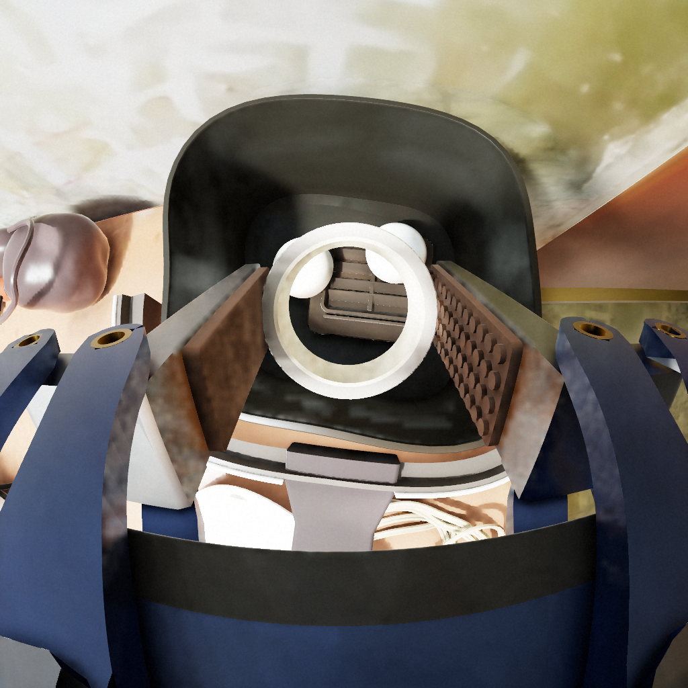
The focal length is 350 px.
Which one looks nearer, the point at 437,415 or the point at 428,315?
the point at 428,315

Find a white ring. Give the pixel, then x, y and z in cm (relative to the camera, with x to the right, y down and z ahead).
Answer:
(275,293), at (-1.7, -1.3, 8.6)

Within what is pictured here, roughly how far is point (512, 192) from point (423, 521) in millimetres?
218

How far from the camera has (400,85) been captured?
0.159 metres

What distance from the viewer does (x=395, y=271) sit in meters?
0.202

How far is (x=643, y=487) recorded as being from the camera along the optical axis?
1.5cm

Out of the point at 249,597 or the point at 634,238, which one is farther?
the point at 634,238

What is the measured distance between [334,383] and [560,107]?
22.8cm

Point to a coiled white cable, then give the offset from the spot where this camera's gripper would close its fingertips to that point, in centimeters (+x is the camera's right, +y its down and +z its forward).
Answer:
(465, 529), offset (8.2, 14.2, 10.7)

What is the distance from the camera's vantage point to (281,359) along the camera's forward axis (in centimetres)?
8.9

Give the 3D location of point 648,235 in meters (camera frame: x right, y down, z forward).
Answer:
(0.481, -0.171, 0.381)

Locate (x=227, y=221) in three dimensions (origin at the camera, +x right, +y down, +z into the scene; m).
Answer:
(-0.074, -0.078, 0.204)

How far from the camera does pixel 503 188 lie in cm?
14.4

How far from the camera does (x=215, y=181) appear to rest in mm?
174

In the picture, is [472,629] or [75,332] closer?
[472,629]

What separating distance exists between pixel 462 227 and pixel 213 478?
24.8 cm

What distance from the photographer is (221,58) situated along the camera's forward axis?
4.99 inches

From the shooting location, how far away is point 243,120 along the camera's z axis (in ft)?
0.483

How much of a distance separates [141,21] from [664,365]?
0.688 feet
